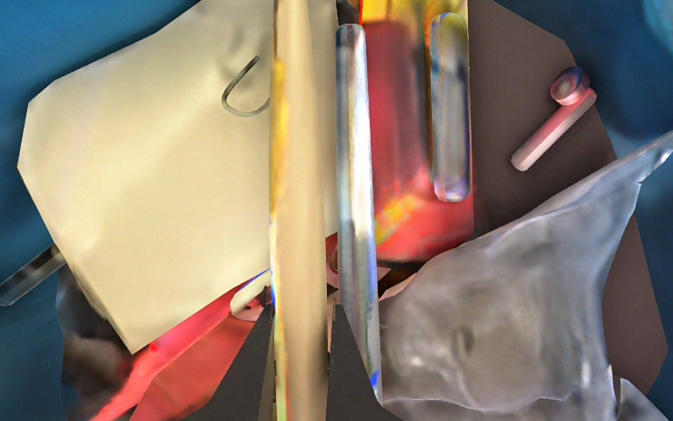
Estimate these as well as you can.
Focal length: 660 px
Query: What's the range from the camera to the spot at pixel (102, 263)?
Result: 18.7 centimetres
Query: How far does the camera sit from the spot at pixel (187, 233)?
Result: 18.5 centimetres
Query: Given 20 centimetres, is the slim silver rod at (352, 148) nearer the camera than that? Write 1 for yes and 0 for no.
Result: 1
